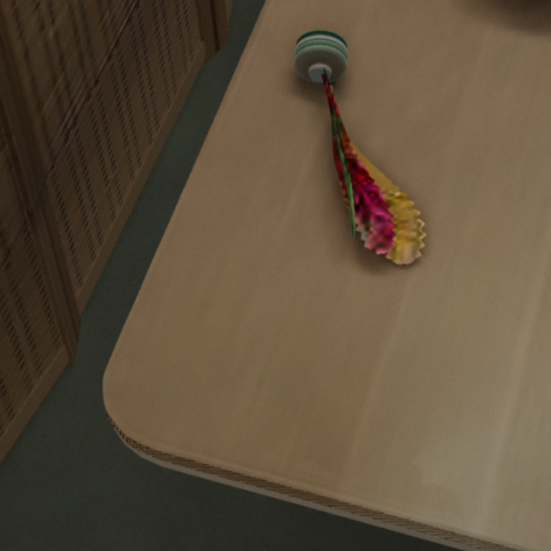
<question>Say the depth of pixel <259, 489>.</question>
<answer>921 mm</answer>
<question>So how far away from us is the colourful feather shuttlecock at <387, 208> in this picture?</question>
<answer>999 mm</answer>
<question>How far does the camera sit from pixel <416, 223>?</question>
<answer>1006 mm</answer>
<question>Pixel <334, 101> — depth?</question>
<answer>1053 mm</answer>
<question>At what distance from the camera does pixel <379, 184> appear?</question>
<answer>1025 mm</answer>
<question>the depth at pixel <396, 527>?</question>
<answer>903 mm</answer>
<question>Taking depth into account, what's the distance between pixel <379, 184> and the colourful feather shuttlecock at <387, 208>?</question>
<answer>32 mm</answer>
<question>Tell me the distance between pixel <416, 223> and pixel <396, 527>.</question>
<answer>221 mm</answer>
